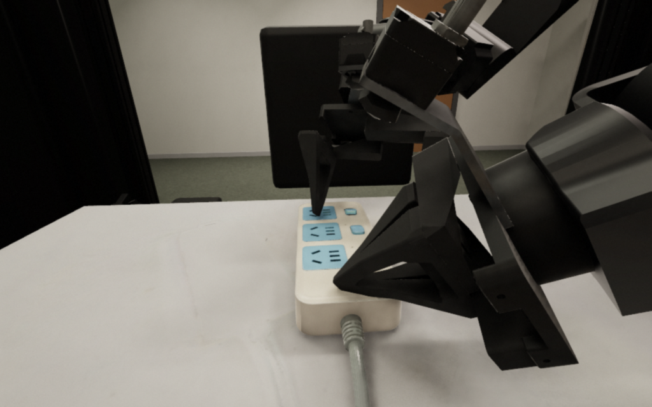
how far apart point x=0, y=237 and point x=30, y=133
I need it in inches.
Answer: 17
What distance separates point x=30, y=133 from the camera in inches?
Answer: 48
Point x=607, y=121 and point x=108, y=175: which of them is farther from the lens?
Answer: point x=108, y=175
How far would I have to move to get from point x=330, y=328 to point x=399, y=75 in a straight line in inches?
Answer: 6
